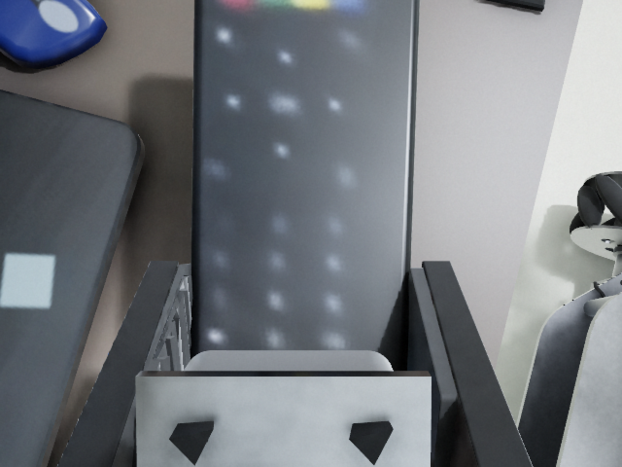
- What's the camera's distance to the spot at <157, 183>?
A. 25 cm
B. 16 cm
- A
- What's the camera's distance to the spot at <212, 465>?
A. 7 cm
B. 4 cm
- A
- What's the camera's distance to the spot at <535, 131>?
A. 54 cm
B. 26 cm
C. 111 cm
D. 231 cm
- B
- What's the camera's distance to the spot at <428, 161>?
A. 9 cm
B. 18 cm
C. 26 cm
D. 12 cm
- C
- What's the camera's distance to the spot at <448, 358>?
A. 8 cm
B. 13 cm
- B
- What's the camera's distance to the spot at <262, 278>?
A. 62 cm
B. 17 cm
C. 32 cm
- B
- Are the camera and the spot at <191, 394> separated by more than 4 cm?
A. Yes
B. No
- A
